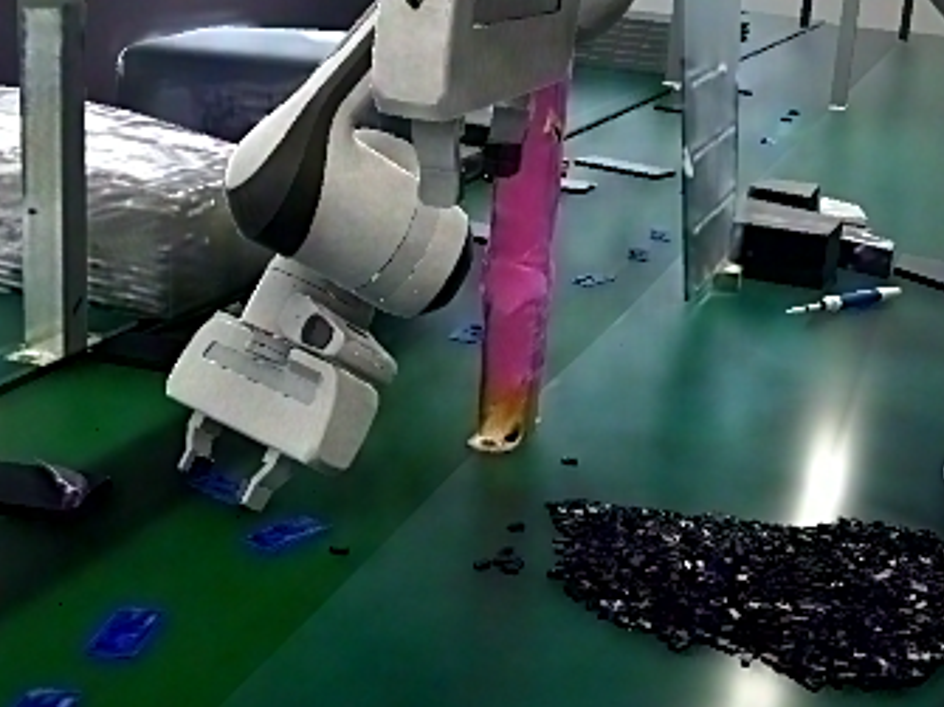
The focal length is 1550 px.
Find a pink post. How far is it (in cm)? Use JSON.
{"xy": [522, 356], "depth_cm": 131.2}
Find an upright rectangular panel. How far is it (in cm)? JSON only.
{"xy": [717, 209], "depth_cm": 207.2}
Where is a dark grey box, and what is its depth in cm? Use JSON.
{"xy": [796, 260], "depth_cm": 202.3}
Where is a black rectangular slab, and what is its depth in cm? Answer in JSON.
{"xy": [32, 488], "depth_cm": 113.4}
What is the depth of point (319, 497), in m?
1.197
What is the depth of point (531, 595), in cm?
105.6
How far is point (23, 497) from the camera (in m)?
1.118
